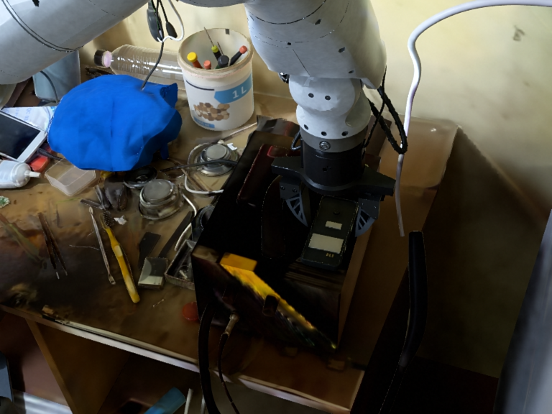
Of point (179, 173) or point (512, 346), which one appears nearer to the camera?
point (179, 173)

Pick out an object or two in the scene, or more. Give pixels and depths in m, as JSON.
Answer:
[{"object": "squat round cylinder", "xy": [157, 208], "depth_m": 1.197}, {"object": "tweezers", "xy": [44, 228], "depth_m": 1.202}, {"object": "blue cloth", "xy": [126, 141], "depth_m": 1.215}, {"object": "black mobile phone", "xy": [329, 236], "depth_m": 0.975}]

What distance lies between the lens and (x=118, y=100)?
1261 mm

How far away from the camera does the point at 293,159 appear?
36.54 inches

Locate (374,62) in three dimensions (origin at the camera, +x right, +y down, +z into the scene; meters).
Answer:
(0.094, -0.138, 0.732)

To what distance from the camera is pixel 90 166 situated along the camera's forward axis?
1.205 meters

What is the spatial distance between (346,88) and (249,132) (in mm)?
601

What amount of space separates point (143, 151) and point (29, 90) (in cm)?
37.3

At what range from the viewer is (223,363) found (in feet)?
3.354

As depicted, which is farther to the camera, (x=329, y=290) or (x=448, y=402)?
(x=448, y=402)

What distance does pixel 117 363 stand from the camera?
1442 mm

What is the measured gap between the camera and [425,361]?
1856 millimetres

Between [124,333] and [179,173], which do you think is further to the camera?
[179,173]

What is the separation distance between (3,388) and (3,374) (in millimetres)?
38

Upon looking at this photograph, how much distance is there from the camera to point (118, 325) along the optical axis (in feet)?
3.517

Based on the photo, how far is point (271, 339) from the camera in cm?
104.4

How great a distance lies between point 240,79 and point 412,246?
47.8 centimetres

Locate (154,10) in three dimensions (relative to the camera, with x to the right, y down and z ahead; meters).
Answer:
(-0.197, -0.318, 1.239)
